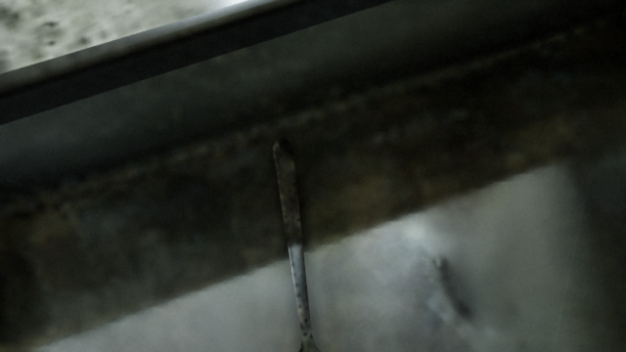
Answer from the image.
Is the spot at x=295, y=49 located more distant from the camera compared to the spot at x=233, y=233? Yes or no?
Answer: no
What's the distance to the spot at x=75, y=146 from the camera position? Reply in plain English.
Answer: Its depth is about 0.209 metres.
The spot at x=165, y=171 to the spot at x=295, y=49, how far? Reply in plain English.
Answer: Approximately 0.138 metres.
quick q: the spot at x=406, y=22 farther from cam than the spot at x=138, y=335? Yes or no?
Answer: no
